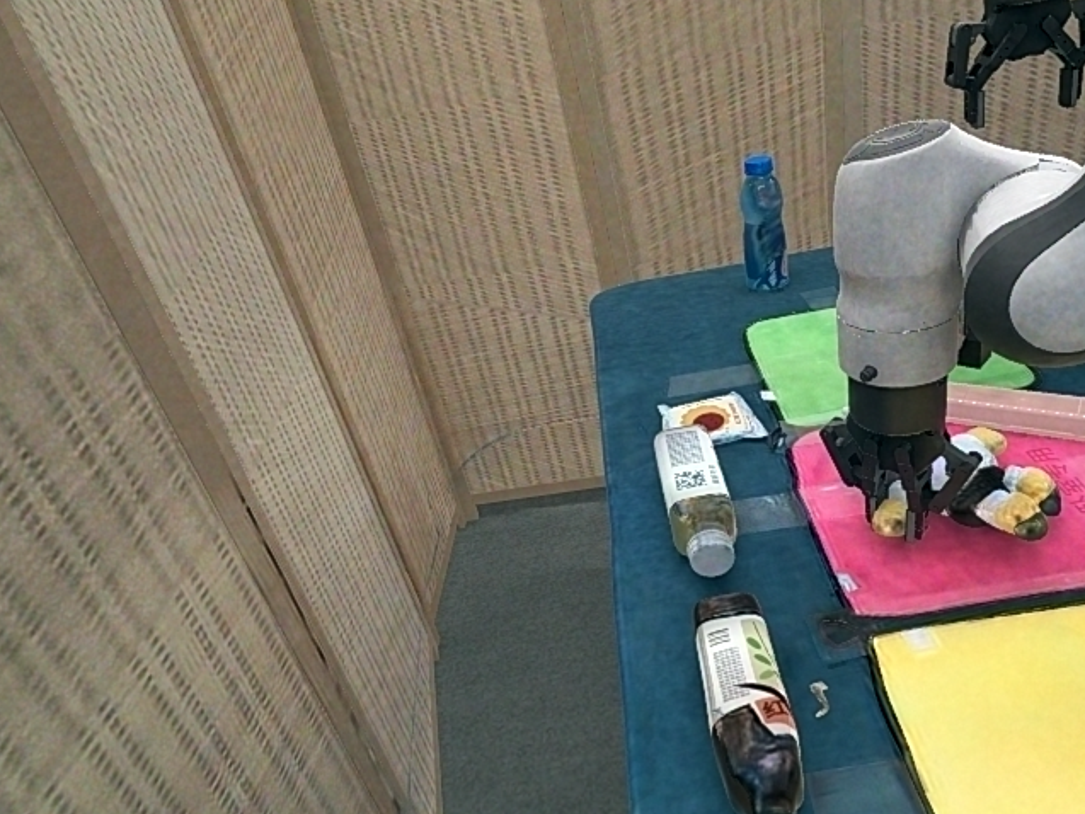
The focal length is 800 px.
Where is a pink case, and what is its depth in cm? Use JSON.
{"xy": [1053, 409], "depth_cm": 80.5}
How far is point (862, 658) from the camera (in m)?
0.622
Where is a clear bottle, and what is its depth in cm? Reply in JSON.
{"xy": [699, 472], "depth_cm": 76.9}
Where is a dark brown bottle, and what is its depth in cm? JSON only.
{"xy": [743, 704], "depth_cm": 53.9}
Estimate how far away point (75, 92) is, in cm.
70.2
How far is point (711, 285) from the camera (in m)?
1.307
